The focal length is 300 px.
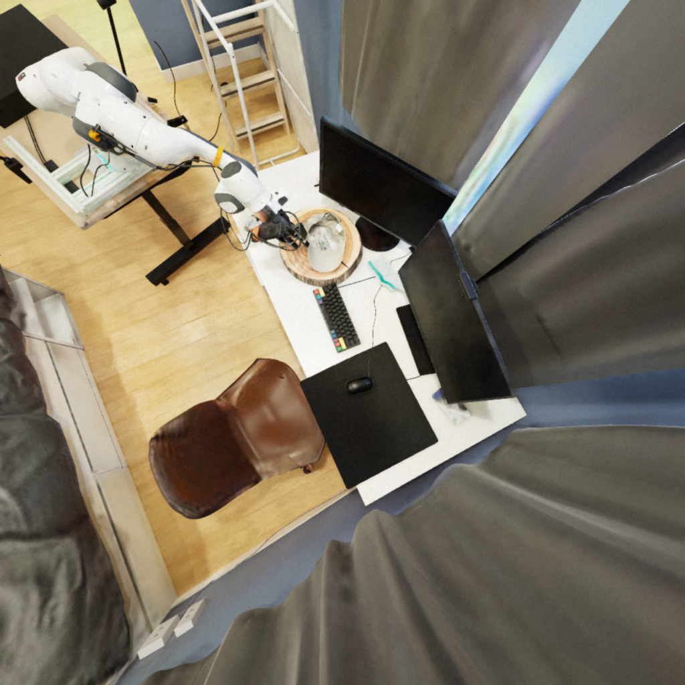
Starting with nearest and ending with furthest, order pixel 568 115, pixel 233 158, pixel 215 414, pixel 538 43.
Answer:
pixel 568 115 < pixel 538 43 < pixel 233 158 < pixel 215 414

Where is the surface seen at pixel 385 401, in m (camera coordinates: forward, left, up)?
(1.194, -0.173, -0.235)

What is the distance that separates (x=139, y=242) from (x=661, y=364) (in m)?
2.607

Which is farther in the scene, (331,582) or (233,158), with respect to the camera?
(233,158)

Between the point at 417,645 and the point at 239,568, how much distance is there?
146.2cm

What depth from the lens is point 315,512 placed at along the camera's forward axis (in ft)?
5.569

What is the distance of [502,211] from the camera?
2.429 feet

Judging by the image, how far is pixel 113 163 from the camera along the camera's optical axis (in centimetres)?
124.5

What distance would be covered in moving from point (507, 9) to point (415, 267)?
644 millimetres

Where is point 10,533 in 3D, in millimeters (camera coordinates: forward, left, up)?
(1062, 1186, -682)

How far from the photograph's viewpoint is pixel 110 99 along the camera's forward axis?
77.4cm

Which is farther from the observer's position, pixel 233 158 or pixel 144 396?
pixel 144 396

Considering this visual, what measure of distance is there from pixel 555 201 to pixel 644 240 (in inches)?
6.73

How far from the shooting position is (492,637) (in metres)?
0.472

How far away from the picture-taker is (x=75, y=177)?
130.6 cm

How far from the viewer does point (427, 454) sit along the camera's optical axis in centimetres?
116.7

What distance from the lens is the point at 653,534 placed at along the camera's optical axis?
493 mm
